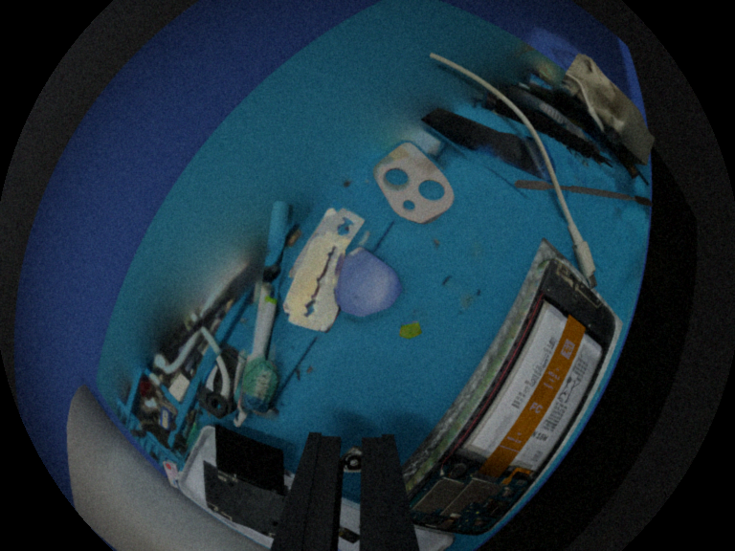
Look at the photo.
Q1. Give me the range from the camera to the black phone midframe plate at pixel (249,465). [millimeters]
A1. 95 millimeters

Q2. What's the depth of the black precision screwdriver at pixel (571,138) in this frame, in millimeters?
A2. 113 millimeters

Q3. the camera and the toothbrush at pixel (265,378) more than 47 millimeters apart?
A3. Yes

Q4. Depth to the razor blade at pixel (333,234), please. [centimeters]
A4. 11.4 centimeters

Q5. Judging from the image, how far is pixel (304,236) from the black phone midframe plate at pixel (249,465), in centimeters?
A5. 11.8 centimeters

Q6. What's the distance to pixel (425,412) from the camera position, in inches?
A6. 4.3 inches

